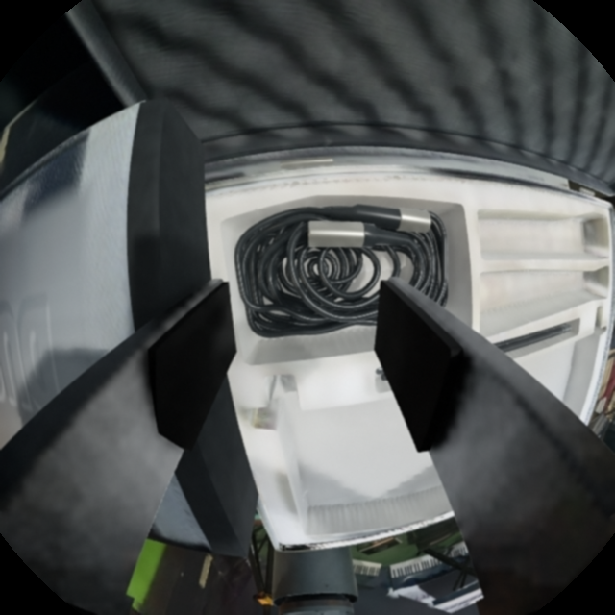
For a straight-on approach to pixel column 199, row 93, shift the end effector 5.9 cm left and 11.1 cm up.
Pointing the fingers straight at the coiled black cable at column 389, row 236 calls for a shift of 5.8 cm right and 2.3 cm up.
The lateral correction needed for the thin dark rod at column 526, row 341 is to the right.
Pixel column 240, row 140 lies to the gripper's left.
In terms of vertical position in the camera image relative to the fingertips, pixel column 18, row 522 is further down.
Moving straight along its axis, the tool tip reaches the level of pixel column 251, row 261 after 11.7 cm.
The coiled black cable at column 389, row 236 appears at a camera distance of 17.3 cm.
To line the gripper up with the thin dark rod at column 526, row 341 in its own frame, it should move 22.6 cm right and 6.7 cm down.
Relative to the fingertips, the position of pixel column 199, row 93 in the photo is higher.
